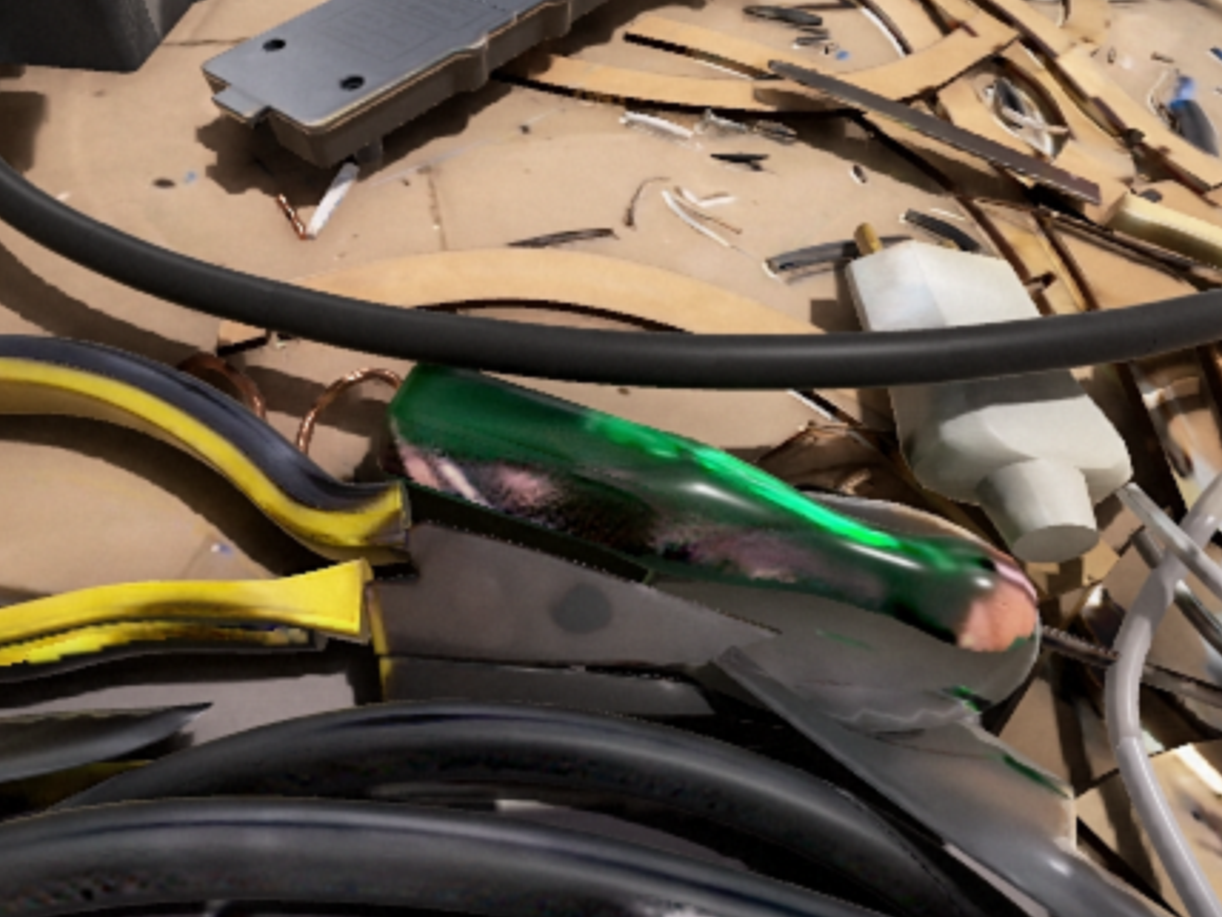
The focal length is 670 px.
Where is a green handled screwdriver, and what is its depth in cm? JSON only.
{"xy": [532, 438], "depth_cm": 10.0}
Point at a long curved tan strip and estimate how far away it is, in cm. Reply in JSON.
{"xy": [1046, 49], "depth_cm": 20.9}
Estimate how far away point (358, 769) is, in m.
0.076
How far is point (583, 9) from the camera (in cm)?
18.9
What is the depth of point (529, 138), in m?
0.179
